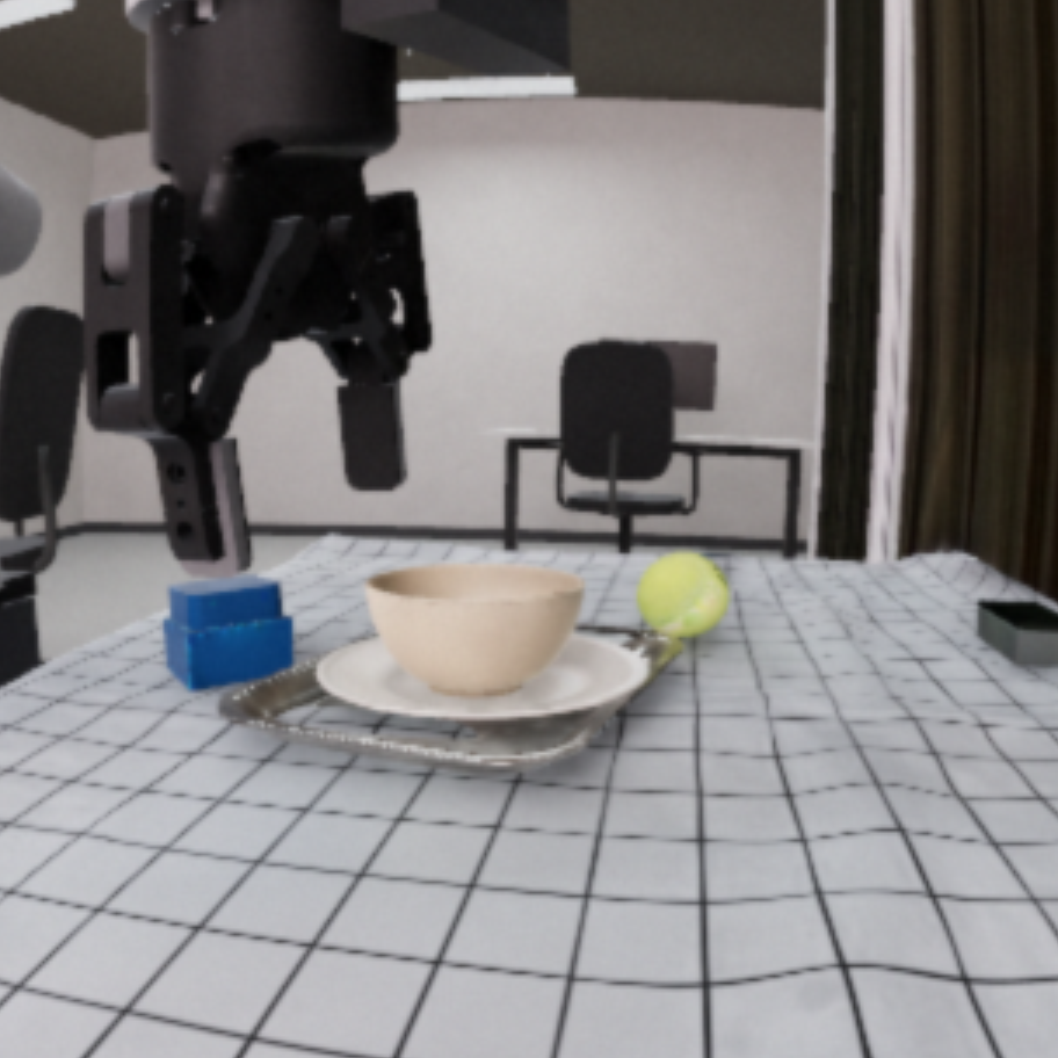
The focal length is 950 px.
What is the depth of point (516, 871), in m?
0.316
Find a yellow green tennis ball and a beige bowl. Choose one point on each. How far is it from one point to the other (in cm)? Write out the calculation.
Yellow green tennis ball: at (680, 603), depth ≈ 64.9 cm
Beige bowl: at (447, 607), depth ≈ 44.5 cm
Offset across the image ≈ 11.5 cm
Depth offset = 64.9 - 44.5 = 20.4 cm
Total distance = sqrt(offset across the image^2 + depth offset^2) = sqrt(11.5^2 + 20.4^2) = 23.4 cm
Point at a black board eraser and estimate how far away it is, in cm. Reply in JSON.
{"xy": [1017, 624], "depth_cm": 60.1}
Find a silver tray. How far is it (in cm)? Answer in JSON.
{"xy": [562, 732], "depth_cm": 45.5}
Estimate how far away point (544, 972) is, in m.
0.257
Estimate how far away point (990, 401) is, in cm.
90.2
